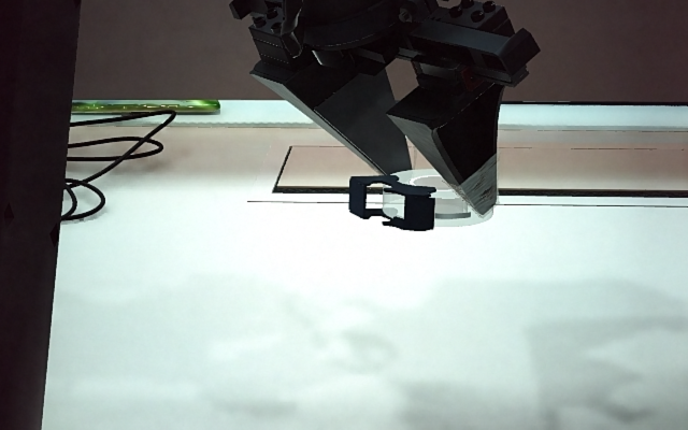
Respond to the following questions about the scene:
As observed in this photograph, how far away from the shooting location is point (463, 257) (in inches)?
41.42

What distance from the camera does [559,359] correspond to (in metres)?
0.922

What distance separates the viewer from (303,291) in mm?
1009

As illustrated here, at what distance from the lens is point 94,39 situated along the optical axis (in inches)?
50.20

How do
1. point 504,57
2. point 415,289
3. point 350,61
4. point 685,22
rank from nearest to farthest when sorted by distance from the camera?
point 504,57 < point 350,61 < point 415,289 < point 685,22

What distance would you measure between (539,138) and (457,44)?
1.530 feet

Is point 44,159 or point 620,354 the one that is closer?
point 44,159

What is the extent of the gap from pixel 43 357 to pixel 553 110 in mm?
853

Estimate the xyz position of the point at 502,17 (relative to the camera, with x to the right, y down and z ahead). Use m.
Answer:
(0.064, -0.079, 0.809)

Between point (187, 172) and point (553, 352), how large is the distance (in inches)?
13.41

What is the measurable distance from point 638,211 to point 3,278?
696 millimetres

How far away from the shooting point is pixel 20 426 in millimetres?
478

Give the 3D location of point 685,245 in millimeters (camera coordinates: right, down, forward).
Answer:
(180, 16, 1063)

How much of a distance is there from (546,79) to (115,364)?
1.415 feet

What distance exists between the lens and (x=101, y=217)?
112.4 centimetres

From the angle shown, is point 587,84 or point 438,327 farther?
point 587,84

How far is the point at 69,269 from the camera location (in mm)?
1046

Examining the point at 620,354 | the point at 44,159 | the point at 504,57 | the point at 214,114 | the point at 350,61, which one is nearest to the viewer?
the point at 44,159

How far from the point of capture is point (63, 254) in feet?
3.505

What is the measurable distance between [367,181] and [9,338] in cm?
42.1

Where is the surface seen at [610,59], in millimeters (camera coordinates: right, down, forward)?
(165, -96, 1248)

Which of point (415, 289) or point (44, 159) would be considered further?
point (415, 289)

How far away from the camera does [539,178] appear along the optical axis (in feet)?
3.849
